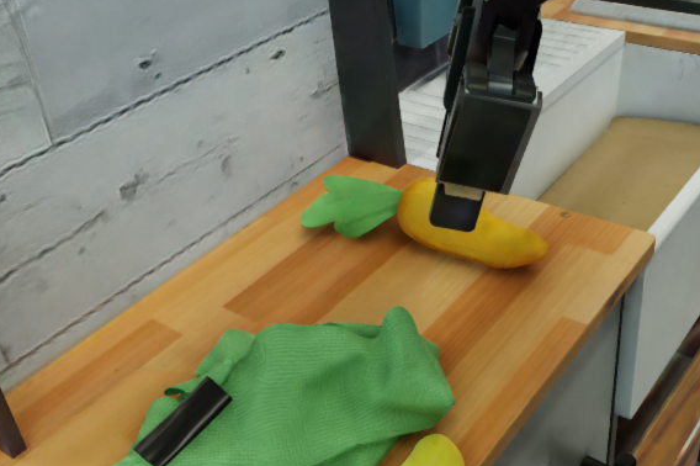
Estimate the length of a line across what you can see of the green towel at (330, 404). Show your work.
Real size ≈ 15.7 cm
Opposite edges: (139, 431), (449, 388)
Size in the image = sqrt((449 - 139)^2 + (431 - 388)^2) = 313 px
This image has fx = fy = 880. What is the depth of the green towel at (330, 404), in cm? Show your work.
Distance from the camera = focal length * real size / size in the image = 880 * 15.7 / 313 = 44.1 cm
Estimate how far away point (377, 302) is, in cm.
52.9
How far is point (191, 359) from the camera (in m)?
0.50
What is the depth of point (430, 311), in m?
0.52
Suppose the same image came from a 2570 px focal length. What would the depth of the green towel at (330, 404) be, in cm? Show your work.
Distance from the camera = focal length * real size / size in the image = 2570 * 15.7 / 313 = 128.9 cm
